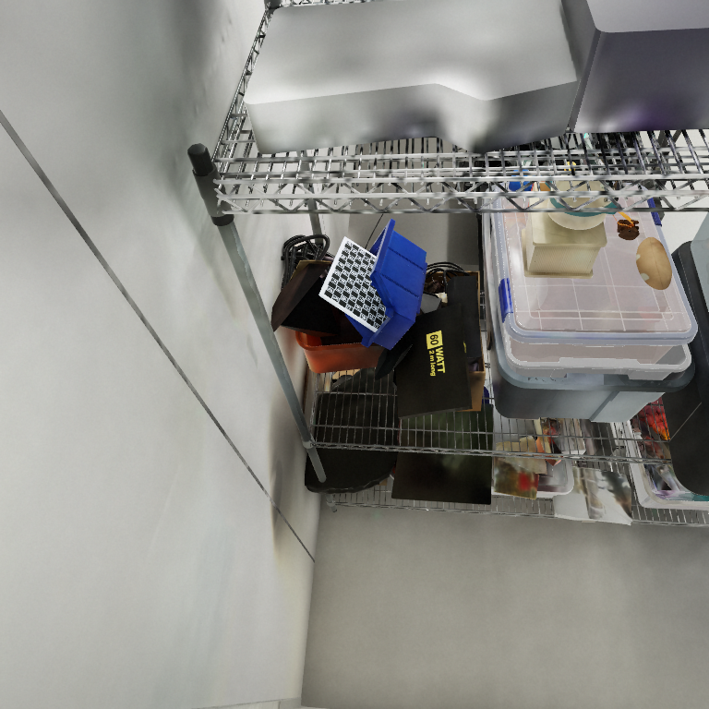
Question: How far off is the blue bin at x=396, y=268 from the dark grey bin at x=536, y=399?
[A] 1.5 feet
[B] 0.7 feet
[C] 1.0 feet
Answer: [A]

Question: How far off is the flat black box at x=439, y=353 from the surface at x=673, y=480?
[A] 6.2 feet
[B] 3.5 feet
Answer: [B]

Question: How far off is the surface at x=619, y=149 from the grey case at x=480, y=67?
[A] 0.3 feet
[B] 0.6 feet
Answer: [B]

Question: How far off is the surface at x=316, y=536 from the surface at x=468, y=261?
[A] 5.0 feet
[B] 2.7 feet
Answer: [A]

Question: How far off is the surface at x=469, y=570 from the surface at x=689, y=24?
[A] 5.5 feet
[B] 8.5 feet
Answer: [A]

